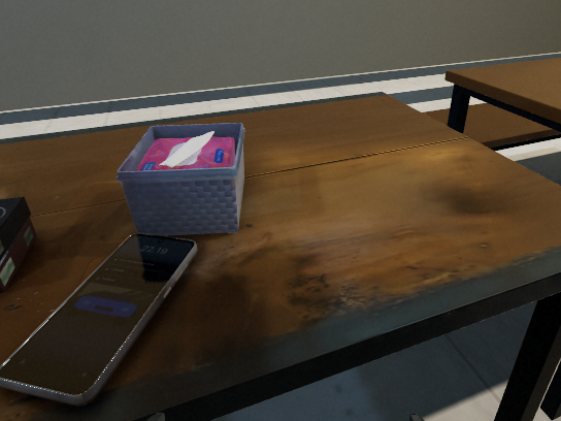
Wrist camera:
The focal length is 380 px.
What side-to-side motion aligns the claw with pixel (x=100, y=400) (cm)?

13.9 centimetres to the left.

How far must the end effector travel sideways and vertically to aim directly at the grey-blue tissue box @ (x=217, y=204) (cm)?

9.0 centimetres to the left, 4.2 centimetres up.

If I want the fingers aimed exactly at pixel (x=78, y=410), how do I shift them without going forward (cm)?

15.1 centimetres to the left, 8.2 centimetres down.

After a 20 centimetres push forward along its pointing axis, is the end effector still shy of pixel (x=78, y=410)?

No.

Robot, is the black smartphone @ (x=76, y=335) under 30 centimetres from your finger tips?

Yes.

How big is the sideways gap from the hand to pixel (x=169, y=292), and which way (cm)?

12.2 centimetres to the left.

